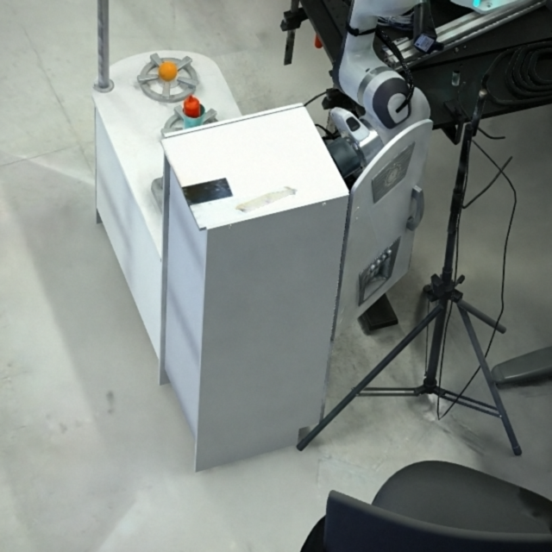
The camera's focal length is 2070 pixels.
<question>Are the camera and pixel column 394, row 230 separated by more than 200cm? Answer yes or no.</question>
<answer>Yes.</answer>
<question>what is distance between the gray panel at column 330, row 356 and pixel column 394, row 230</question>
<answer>32cm.</answer>
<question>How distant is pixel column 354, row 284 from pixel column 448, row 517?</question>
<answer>57cm.</answer>
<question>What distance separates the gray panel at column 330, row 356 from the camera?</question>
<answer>438cm.</answer>
